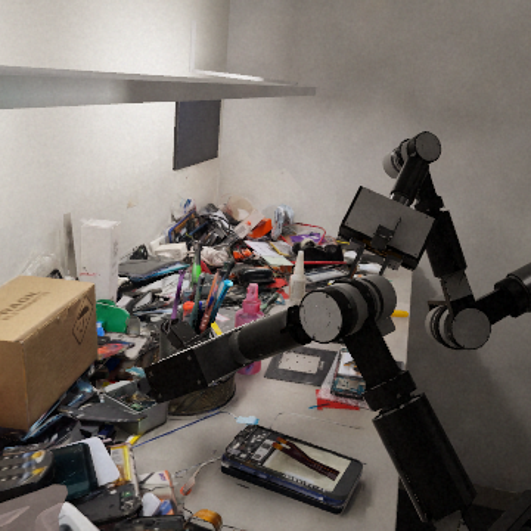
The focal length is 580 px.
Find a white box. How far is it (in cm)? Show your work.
Pixel: (92, 257)
Edges: (79, 260), (119, 262)
Size in pixels = √((119 - 79)² + (262 - 260)²) = 40 px
Physical size ≈ 6.5 cm
Depth = focal length · physical size / size in pixels = 580 · 6.5 / 40 = 94.2 cm
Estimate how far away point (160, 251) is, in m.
1.317
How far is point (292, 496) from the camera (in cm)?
67.6
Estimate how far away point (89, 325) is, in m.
0.769
